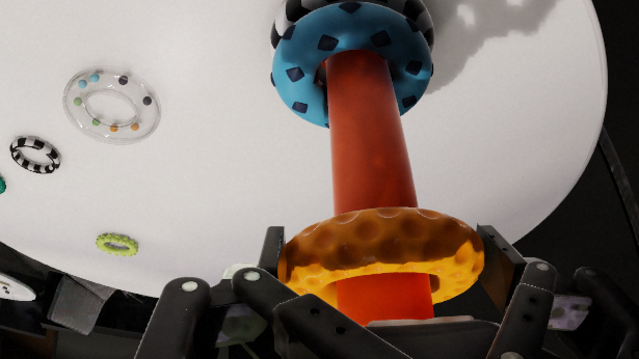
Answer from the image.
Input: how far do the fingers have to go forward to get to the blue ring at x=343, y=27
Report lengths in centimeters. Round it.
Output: 5 cm
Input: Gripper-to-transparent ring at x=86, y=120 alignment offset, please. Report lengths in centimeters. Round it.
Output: left by 21 cm / up by 4 cm
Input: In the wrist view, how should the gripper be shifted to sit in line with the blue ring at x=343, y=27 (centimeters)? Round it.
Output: left by 1 cm / up by 9 cm
